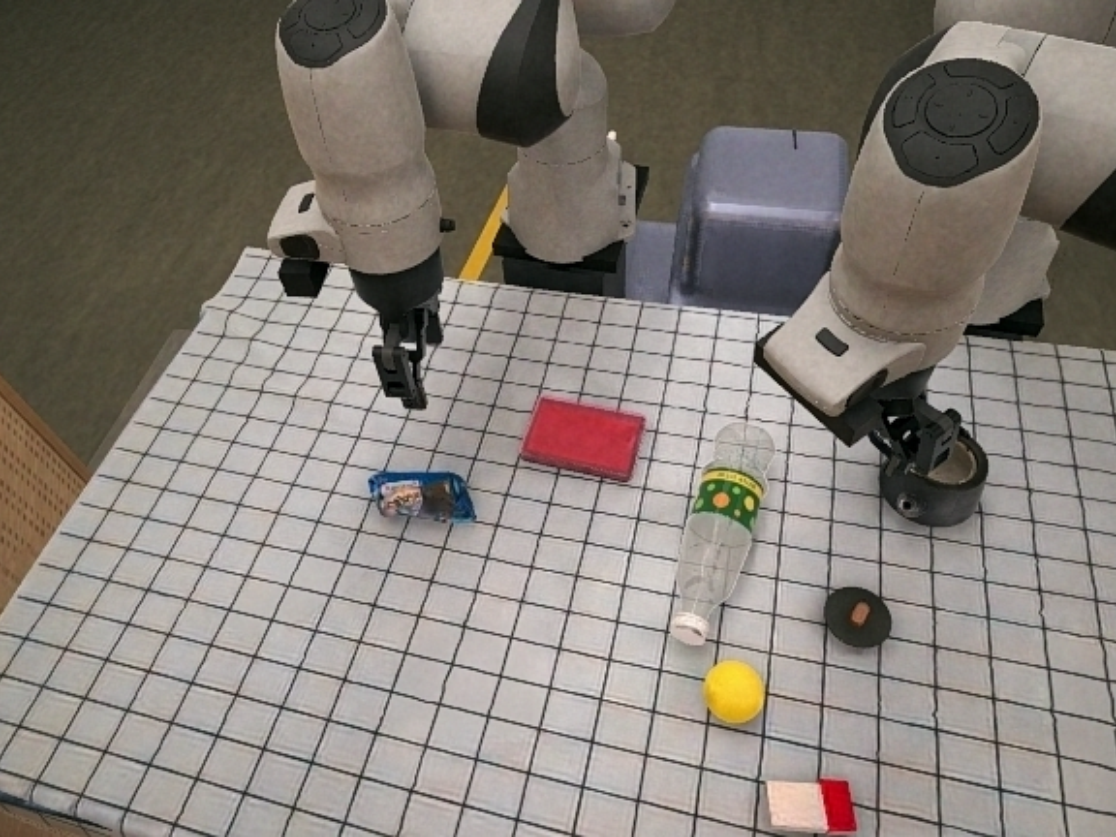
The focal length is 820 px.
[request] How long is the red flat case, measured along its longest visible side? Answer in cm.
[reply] Looks like 12.4 cm.
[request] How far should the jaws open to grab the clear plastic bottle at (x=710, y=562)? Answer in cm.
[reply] 6.0 cm or so.
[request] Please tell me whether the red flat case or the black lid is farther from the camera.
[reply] My answer is the red flat case.
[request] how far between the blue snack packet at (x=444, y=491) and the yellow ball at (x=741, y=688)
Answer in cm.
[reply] They're about 34.1 cm apart.
